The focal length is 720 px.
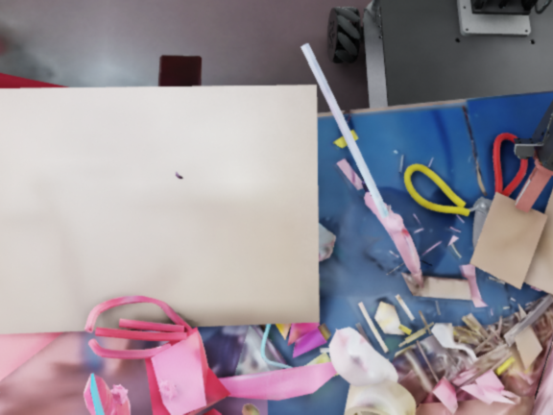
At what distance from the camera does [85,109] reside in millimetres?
948

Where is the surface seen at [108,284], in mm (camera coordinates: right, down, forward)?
(-221, 101, 945)

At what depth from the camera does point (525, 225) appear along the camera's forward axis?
3.369ft

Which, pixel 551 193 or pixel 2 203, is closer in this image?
pixel 2 203

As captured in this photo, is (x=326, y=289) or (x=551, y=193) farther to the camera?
(x=551, y=193)

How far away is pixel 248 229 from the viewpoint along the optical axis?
3.139ft

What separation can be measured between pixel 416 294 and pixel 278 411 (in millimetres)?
249

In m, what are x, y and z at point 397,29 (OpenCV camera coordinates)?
(0.290, -0.426, 1.727)

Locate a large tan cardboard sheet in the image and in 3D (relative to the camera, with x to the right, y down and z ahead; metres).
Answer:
[67,185], at (-0.274, -0.028, 0.944)

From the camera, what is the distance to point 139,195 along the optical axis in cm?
94.9

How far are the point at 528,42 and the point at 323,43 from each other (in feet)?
1.849

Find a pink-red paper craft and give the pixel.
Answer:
(181, 388)

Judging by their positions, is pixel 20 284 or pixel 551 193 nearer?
pixel 20 284

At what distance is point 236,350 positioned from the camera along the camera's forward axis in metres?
0.965

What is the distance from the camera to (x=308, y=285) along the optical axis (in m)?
0.960

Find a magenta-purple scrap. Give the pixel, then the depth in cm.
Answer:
[314,336], 97.0 cm

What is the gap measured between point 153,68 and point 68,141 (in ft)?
3.503

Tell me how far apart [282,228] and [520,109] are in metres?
0.434

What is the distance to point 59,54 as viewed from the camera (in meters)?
1.953

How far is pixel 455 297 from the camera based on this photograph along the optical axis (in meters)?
1.013
